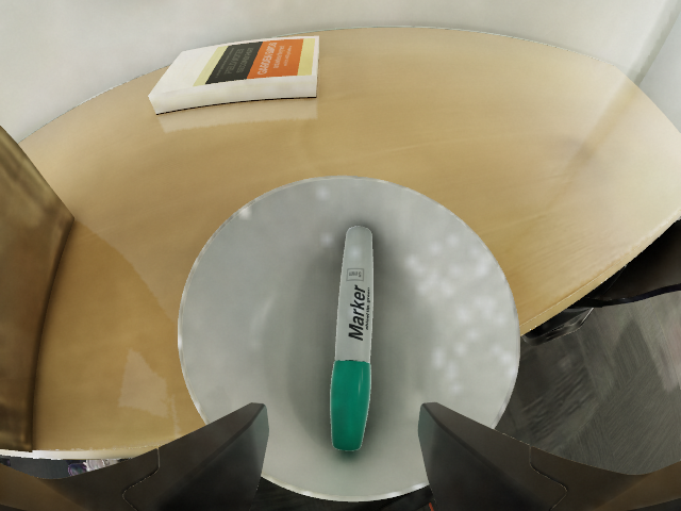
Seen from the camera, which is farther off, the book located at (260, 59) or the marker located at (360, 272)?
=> The book.
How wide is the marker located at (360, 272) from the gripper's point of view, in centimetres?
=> ~2.0cm.
